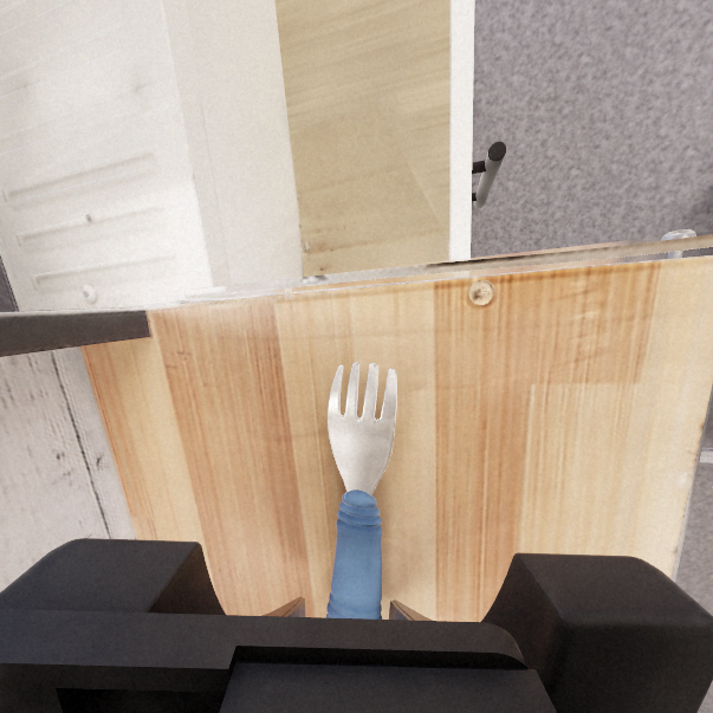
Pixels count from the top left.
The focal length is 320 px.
### Report the depth value at the spot at 658,605. (in mm)
35 mm

### In terms of depth, which comes first from the camera: the spot at 278,435 or the spot at 19,597?
The spot at 19,597

### Between the fork at 367,466 and the spot at 211,361, how far is it? (in mm)
81 mm

### I'm wondering how far the spot at 278,435 is from the spot at 88,377. (in mm)
108 mm

### Report the depth value at the fork at 367,466. (in mm)
117 mm

